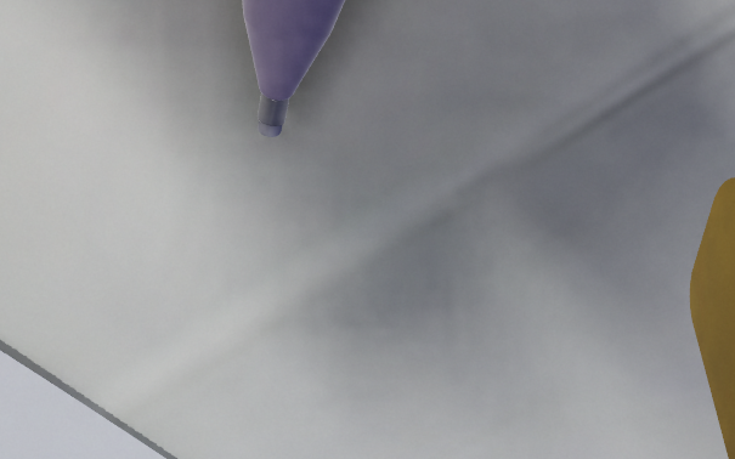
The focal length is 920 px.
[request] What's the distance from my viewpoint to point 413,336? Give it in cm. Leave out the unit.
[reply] 23.6
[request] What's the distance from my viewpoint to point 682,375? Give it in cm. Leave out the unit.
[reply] 24.7
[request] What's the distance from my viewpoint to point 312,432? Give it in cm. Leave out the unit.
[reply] 25.4
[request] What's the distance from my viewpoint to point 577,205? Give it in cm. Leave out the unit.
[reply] 21.5
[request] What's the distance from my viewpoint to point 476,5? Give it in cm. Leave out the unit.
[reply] 18.7
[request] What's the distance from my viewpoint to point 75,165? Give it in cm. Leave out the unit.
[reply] 20.4
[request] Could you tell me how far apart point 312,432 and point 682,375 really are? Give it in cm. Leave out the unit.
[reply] 10.0
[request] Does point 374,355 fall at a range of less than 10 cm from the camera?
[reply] no
